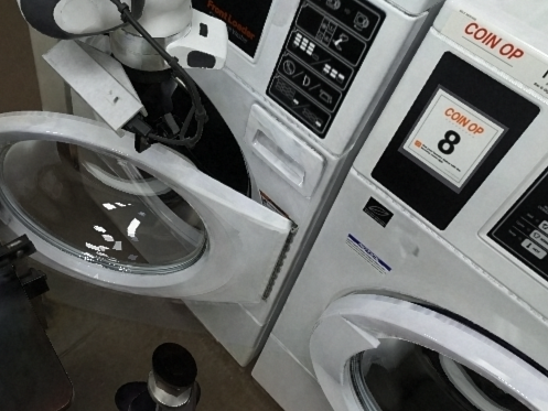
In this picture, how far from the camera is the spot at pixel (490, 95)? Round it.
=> 59 cm.
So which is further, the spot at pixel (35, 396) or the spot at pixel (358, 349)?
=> The spot at pixel (358, 349).
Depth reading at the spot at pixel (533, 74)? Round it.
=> 56 cm.
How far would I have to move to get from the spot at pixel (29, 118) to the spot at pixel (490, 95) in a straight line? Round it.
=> 62 cm.
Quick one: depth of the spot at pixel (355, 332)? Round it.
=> 88 cm.
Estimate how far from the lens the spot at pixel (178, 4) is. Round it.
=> 53 cm.
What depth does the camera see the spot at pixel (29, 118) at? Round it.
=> 80 cm.
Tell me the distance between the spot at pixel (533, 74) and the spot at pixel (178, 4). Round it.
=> 35 cm.
